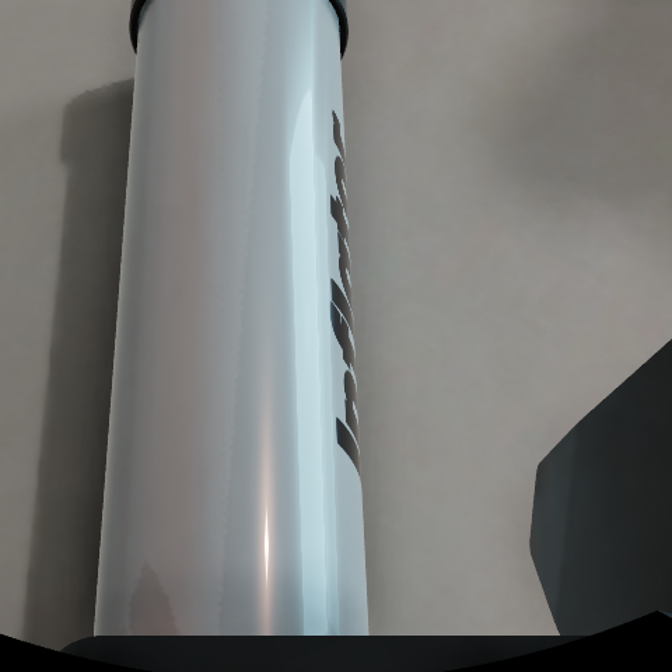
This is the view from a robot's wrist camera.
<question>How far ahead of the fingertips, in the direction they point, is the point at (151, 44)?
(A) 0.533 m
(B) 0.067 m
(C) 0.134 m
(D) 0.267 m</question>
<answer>B</answer>
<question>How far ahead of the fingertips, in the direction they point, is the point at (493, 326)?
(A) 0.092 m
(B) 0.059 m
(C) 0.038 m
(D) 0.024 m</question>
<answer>B</answer>
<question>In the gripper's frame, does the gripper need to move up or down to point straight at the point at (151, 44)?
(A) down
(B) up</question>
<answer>B</answer>
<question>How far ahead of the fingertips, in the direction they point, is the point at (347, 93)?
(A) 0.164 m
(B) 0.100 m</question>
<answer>B</answer>
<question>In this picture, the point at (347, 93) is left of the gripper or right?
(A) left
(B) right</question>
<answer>B</answer>
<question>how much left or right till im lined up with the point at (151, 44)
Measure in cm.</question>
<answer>left 1.4 cm</answer>
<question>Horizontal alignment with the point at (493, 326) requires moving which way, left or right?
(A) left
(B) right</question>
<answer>B</answer>
